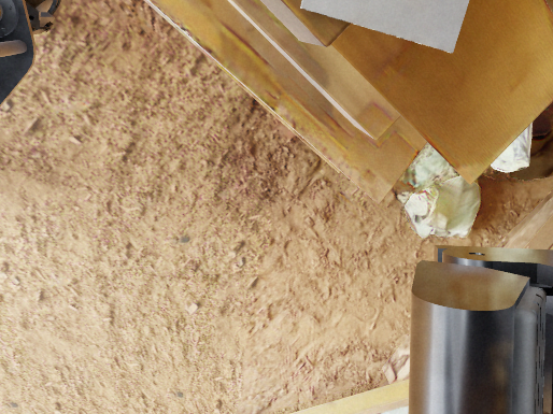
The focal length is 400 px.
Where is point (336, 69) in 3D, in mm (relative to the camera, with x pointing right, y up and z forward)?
(45, 103, 287)

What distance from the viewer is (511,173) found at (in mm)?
1132

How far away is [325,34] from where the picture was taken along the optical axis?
0.138m

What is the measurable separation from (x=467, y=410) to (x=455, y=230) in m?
1.197

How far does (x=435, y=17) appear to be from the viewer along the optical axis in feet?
0.459

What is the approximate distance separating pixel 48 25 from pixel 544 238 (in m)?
1.447

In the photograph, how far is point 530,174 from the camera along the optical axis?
1128 millimetres

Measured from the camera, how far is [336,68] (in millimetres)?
286

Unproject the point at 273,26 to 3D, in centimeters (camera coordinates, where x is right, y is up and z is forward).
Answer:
(-0.1, 12.5, 26.9)

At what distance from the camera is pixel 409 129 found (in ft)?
1.193

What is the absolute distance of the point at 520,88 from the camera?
249mm

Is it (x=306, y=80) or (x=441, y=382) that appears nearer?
(x=441, y=382)

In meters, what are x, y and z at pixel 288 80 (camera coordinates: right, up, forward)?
(0.011, 0.108, 0.331)

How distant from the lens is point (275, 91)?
0.334 m

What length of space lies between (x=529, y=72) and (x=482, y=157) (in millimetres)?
65

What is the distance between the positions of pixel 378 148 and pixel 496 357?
1.114ft

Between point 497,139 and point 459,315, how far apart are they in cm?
27.0

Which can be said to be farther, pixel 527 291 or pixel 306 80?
pixel 306 80

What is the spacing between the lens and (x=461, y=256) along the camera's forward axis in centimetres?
7.1
